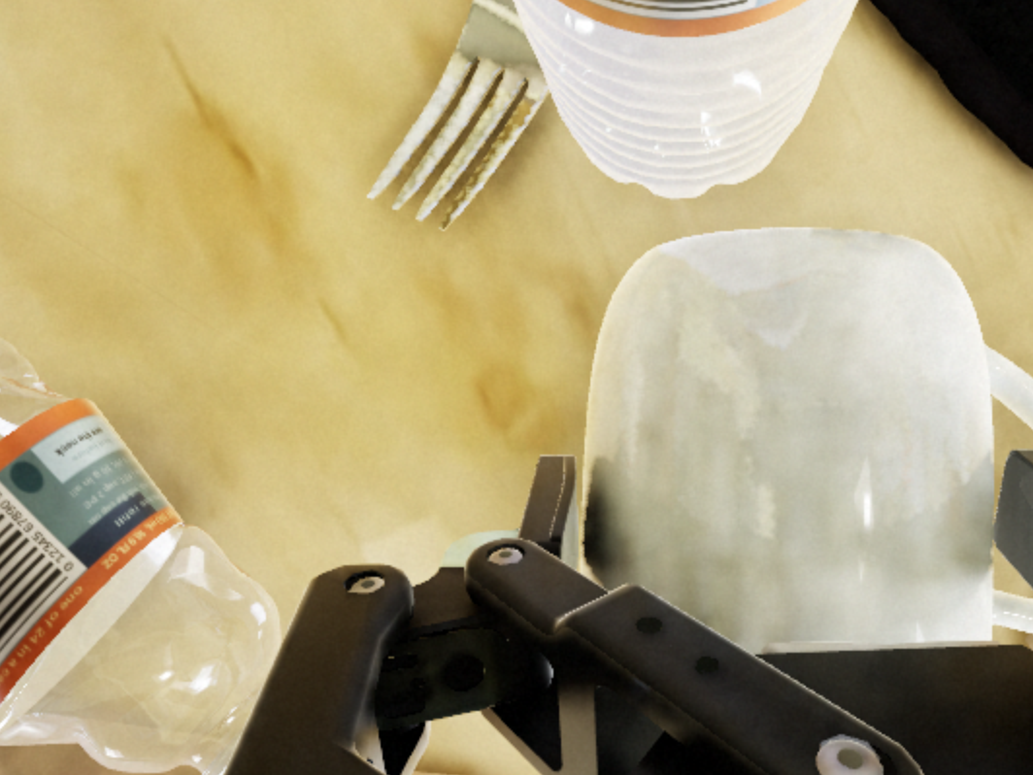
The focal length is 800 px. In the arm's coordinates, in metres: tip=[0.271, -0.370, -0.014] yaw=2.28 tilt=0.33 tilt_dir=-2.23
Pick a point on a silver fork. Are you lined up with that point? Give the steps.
Silver fork: pixel (509, 45)
Going straight down, the gripper lands at: (763, 452)
Offset right in the picture: about -0.062 m
Offset up in the picture: about 0.102 m
Picture right, in the arm's axes = (cos(yaw), sin(yaw)) = (cos(2.28), sin(2.28)) = (-0.651, 0.759)
Picture up, in the arm's axes = (-sin(yaw), cos(yaw)) = (-0.759, -0.651)
Move = offset right * picture right + offset up * picture up = -0.062 * (-0.651, 0.759) + 0.102 * (-0.759, -0.651) = (-0.037, -0.113) m
Target = tip + move = (0.271, -0.370) + (-0.037, -0.113) = (0.234, -0.483) m
Length of the move = sqrt((-0.037)^2 + (-0.113)^2) = 0.119 m
Lined up (within 0.02 m)? 0.119 >= 0.02, so no
